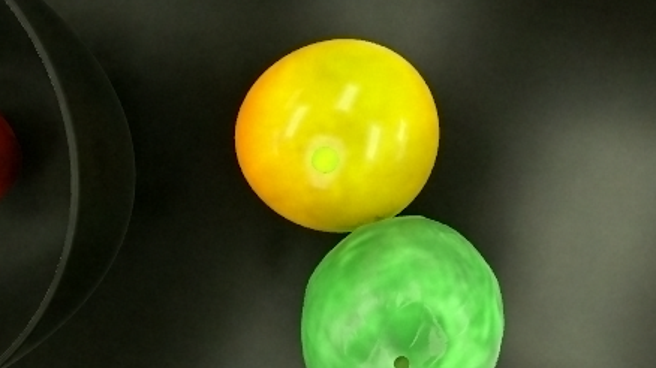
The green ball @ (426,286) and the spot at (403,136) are 1.9 inches apart.
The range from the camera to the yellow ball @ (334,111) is 4.9 inches.
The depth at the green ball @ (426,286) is 4.5 inches.
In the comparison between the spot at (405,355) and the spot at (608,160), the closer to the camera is the spot at (405,355).
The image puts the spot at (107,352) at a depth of 8.1 inches.
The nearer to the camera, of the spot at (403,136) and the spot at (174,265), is the spot at (403,136).
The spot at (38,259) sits 7.9 inches from the camera.
